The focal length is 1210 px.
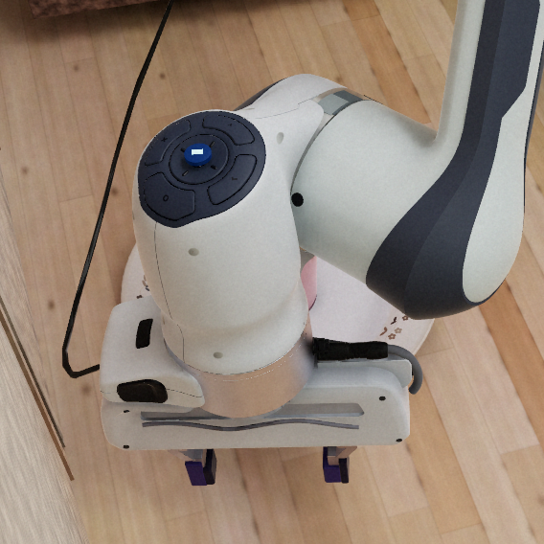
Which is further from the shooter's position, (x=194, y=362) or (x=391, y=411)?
(x=391, y=411)

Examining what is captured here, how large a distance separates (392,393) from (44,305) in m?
0.418

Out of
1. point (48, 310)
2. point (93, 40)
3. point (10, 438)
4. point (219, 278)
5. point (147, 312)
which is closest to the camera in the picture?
point (10, 438)

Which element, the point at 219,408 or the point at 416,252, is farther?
the point at 219,408

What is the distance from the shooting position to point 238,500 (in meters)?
0.927

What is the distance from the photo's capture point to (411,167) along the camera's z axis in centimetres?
64.1

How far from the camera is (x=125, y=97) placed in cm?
121.3

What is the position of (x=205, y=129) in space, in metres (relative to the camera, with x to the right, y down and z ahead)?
(-0.035, -0.074, 0.633)

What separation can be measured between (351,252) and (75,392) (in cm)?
41.0

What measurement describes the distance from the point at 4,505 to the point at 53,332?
608 mm

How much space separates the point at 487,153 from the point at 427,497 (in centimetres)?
37.4

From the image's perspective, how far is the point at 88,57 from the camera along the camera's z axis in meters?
1.253

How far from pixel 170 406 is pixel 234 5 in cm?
65.2

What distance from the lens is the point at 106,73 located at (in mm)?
1237

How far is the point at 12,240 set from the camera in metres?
1.057

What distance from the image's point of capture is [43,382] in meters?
0.967

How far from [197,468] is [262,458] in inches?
4.63

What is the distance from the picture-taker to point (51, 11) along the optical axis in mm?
1234

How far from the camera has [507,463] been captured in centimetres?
92.8

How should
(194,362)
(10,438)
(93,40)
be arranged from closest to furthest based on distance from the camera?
1. (10,438)
2. (194,362)
3. (93,40)

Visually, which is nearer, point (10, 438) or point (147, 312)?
point (10, 438)

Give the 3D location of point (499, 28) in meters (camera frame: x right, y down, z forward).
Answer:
(0.112, -0.120, 0.598)

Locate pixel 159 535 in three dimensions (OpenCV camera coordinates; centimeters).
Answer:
(-8.5, 20.0, 91.4)
